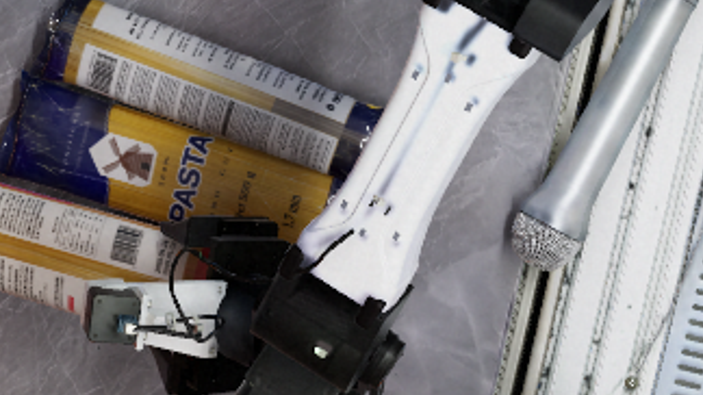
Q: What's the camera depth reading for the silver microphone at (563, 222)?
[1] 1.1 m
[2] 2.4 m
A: 1
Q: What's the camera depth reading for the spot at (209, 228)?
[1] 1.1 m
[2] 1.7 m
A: 1
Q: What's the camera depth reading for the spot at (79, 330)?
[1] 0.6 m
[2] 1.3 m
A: 2
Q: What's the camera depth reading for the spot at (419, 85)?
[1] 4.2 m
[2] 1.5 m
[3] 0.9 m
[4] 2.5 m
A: 3
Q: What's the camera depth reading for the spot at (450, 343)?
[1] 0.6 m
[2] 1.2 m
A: 2
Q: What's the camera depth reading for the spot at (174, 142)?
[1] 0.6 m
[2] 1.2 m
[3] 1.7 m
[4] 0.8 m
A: 2
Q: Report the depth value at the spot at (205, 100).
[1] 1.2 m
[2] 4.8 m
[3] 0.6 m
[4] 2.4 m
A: 1
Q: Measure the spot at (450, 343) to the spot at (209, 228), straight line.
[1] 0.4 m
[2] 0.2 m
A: 2
